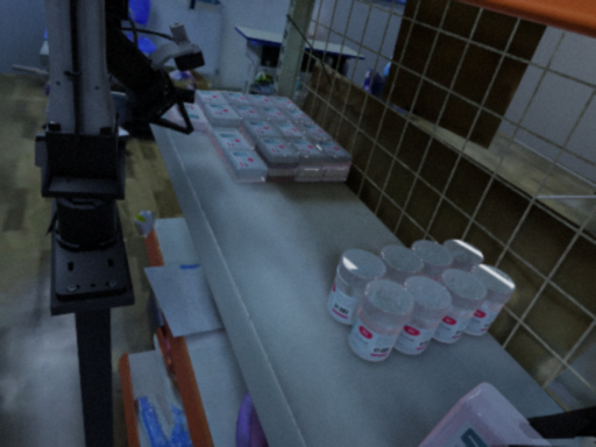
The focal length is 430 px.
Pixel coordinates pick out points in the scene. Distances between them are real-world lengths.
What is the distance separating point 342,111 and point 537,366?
1.797ft

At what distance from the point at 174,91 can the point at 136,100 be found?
0.06 metres

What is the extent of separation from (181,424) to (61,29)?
3.487ft

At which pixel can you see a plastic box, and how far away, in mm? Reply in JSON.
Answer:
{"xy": [192, 113], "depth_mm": 739}

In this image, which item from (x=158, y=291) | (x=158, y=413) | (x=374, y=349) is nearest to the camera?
(x=374, y=349)

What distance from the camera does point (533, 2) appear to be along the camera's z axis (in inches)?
5.42

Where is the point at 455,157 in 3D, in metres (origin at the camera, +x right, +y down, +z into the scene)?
(0.227, -0.095, 0.622)

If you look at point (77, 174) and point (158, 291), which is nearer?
point (77, 174)

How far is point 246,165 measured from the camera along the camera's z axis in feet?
2.44

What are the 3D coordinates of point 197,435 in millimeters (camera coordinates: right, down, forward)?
(-156, 329, 669)

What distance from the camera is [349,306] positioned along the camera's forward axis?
49.0cm

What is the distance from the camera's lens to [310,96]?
3.251 ft

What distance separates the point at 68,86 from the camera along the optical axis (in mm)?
414

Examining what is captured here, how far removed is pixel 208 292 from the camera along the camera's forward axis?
2.998ft

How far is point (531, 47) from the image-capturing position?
518 mm

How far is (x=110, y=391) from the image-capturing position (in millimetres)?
659

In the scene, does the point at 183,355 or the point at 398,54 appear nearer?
the point at 398,54

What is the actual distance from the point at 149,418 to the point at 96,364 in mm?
654

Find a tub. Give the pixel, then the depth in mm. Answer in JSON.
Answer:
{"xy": [378, 340], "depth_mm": 447}
